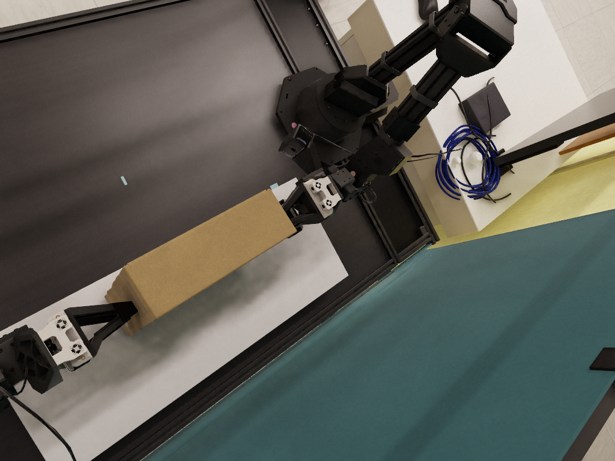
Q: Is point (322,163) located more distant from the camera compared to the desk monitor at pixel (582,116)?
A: No.
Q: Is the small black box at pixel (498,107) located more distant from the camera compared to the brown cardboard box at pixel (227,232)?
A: Yes.
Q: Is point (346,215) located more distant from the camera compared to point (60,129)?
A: Yes.
